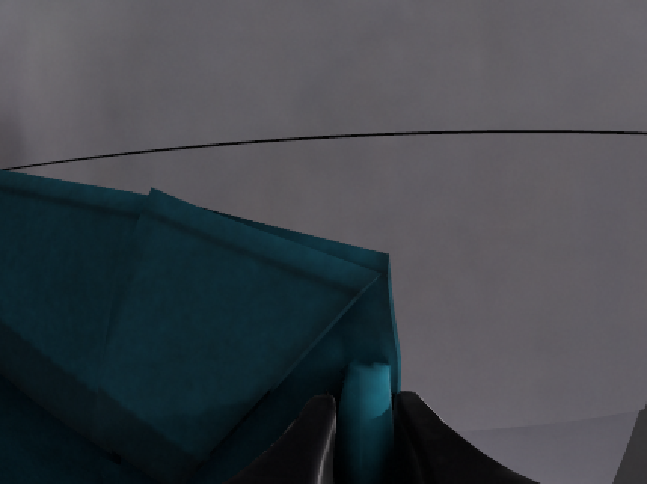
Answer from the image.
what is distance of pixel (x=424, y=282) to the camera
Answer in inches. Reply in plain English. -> Approximately 19.3 in.
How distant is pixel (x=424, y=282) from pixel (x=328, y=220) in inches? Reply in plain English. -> roughly 5.1 in
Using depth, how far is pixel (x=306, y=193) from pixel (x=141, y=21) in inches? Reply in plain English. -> Estimated: 11.2 in.
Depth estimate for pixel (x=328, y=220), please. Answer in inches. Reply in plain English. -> Roughly 19.1 in from the viewpoint.
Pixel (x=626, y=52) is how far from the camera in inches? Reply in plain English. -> That's 14.4 in.
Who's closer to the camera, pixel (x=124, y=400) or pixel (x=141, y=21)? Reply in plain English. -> Pixel (x=124, y=400) is closer to the camera.
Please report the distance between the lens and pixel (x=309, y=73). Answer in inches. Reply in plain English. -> Estimated at 17.2 in.
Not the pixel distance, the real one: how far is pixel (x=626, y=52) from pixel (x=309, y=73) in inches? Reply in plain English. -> Somewhere around 13.7 in.
